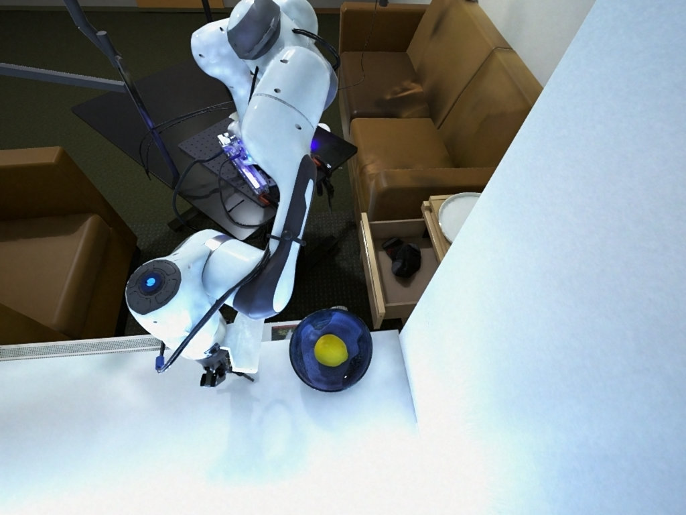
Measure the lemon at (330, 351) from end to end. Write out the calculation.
Actual span ≈ 7.1 cm
Endpoints: (318, 339), (341, 362)
Apparent span = √((341 - 318)² + (362 - 339)²) = 33 px
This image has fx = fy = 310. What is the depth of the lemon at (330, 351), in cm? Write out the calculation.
Depth = focal length · actual span / apparent span = 310 · 7.1 / 33 = 66.7 cm
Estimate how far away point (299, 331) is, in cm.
72.1
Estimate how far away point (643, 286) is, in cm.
18.9
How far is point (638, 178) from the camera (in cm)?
18.8
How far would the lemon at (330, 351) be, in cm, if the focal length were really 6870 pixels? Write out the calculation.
Depth = focal length · actual span / apparent span = 6870 · 7.1 / 33 = 1478.1 cm
